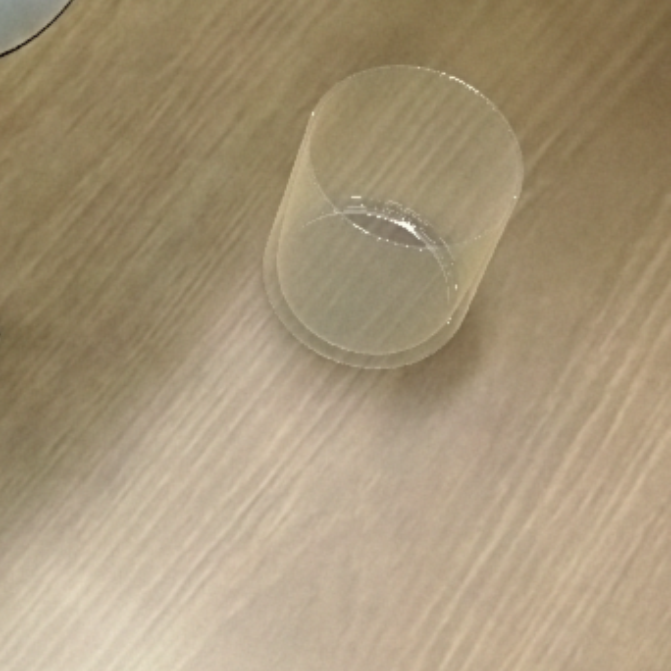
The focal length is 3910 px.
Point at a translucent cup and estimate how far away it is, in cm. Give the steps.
Pixel: (440, 193)
Opposite edges: (323, 356), (451, 76)
Size in the image = √((451 − 323)² + (356 − 76)²) = 308 px
Real size ≈ 11.5 cm
Depth = focal length × real size ÷ size in the image = 3910 × 11.5 ÷ 308 = 146.0 cm
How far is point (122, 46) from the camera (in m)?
1.543
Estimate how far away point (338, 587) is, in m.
1.434
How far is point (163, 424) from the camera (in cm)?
145.9
